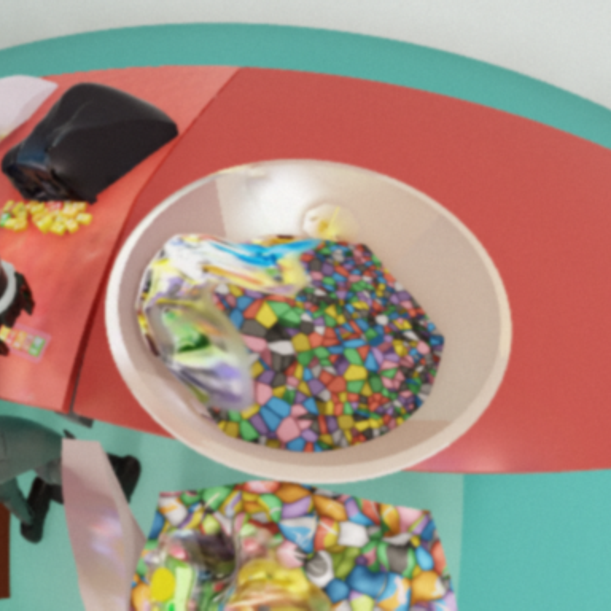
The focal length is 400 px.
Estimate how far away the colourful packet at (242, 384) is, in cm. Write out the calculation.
Actual size ≈ 8.9 cm
Endpoints: (191, 373), (287, 395)
Size in pixels = √((287 − 191)² + (395 − 373)²) = 98 px
Distance = focal length × actual size / size in pixels = 400 × 8.9 / 98 = 36.3 cm
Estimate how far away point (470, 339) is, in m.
0.393
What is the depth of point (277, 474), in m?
0.275
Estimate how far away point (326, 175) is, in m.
0.486
